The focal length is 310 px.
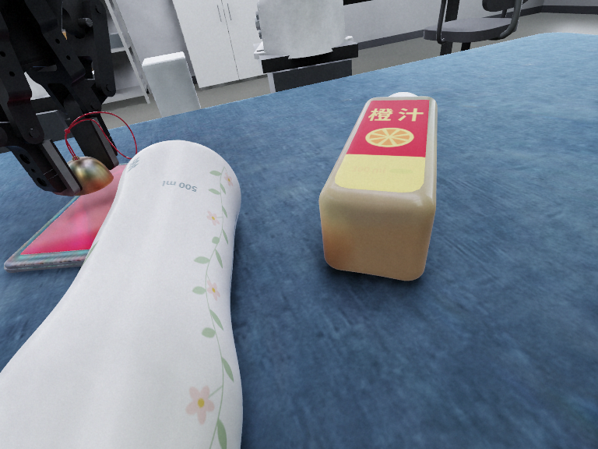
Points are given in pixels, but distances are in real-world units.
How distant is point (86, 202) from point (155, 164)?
0.437 ft

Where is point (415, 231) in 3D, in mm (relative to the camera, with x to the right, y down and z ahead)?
(46, 3, 123)

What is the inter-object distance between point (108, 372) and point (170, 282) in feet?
0.10

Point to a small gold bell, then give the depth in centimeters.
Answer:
(96,170), 21.4 centimeters

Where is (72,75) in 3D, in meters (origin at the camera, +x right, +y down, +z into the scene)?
(-0.137, -0.090, 0.187)

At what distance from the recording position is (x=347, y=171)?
0.454 feet

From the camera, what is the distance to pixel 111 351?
0.07 meters

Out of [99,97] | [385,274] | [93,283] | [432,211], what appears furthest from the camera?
[99,97]

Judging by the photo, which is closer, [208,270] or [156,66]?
[208,270]

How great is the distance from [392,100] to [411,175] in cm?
9.8

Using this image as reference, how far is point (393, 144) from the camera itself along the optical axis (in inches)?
6.03

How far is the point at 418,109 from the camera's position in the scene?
0.18 m

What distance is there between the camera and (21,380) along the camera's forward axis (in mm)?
62

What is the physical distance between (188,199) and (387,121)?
11.8 cm

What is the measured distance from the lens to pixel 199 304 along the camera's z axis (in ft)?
0.29

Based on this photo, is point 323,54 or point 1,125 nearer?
point 1,125

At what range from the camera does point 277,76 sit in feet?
1.75

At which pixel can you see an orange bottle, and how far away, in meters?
(378,205), 0.122 meters

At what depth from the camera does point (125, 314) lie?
0.07 m
